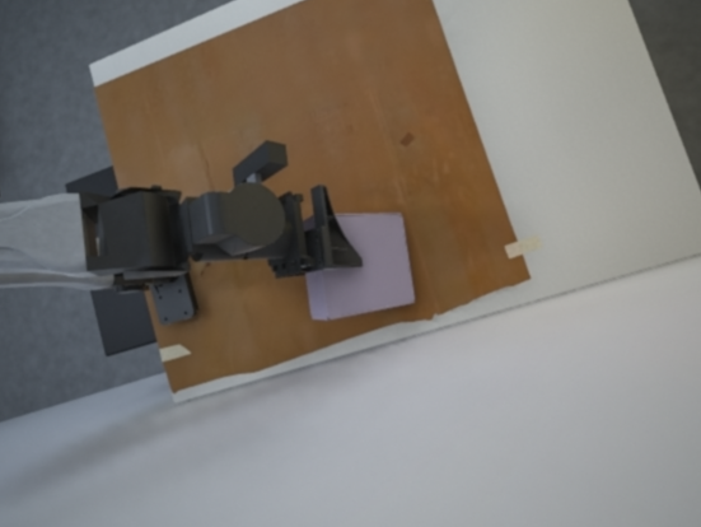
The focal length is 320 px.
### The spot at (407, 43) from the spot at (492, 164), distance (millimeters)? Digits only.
253

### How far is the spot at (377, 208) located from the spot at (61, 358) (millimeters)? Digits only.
1712

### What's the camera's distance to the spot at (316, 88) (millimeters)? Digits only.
572

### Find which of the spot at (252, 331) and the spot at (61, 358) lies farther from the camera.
spot at (61, 358)

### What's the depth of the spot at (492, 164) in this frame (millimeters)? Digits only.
538

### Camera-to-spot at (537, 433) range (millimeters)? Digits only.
185

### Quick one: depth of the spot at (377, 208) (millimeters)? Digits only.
551

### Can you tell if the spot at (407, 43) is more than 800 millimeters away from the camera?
no

